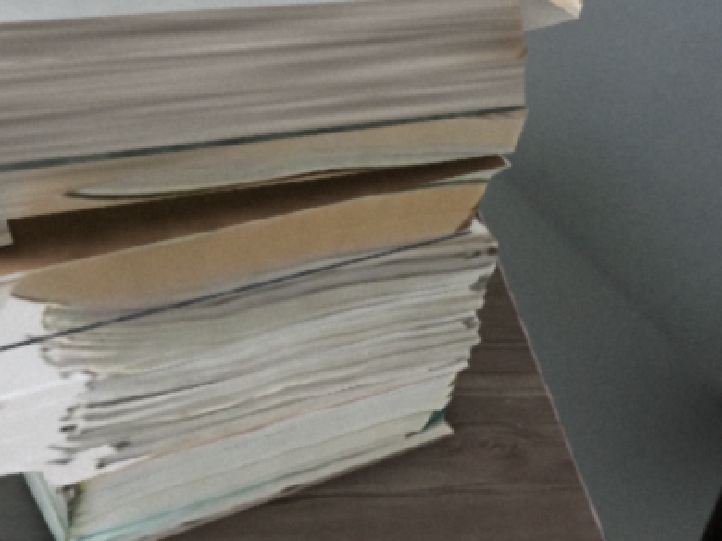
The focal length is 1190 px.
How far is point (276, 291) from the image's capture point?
1.576 feet

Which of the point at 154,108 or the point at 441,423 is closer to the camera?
the point at 154,108

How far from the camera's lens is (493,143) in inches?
20.28

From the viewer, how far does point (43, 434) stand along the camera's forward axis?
1.474 ft

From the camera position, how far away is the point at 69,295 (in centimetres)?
43.9

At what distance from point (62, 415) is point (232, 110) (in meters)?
0.134

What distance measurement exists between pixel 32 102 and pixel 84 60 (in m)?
0.024

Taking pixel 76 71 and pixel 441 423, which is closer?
pixel 76 71

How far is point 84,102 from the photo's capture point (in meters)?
0.420

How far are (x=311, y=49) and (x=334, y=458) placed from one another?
213 millimetres

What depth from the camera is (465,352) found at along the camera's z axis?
54.7 centimetres

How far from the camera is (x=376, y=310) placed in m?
0.506

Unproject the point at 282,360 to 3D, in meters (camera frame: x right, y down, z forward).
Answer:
(-0.033, 0.037, 0.492)

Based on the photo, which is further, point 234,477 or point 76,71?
point 234,477

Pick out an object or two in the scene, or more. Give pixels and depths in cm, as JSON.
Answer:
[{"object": "stacked book", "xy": [43, 197], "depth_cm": 42.3}]

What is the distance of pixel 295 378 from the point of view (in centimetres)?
50.4

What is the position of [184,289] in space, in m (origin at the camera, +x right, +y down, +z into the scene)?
(-0.069, 0.008, 0.462)

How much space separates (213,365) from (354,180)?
0.318 ft
